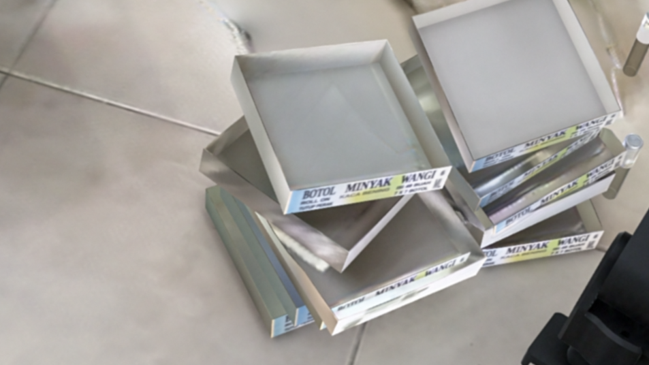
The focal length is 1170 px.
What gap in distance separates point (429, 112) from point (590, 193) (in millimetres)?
166

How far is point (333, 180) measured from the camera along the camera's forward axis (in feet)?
3.106

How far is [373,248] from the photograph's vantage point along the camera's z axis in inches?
38.17

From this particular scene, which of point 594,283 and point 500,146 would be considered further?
point 500,146

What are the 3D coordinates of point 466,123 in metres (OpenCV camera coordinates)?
(0.126, -0.052, 1.028)

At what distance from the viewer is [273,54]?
98.7 cm

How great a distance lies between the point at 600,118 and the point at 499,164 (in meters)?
0.099

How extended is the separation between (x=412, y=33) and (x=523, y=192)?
175 mm

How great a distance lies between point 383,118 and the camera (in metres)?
1.002

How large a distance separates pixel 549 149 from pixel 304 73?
0.772 feet

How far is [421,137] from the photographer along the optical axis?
988mm

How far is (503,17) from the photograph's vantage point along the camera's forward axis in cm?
106.6

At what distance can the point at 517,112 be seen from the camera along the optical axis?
3.392 ft

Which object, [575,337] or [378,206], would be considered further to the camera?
[378,206]

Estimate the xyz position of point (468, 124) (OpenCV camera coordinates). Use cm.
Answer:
(12.8, -5.1, 102.8)

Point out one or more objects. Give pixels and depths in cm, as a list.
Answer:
- tray (331, 99): 100.4 cm

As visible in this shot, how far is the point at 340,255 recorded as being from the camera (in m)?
0.913
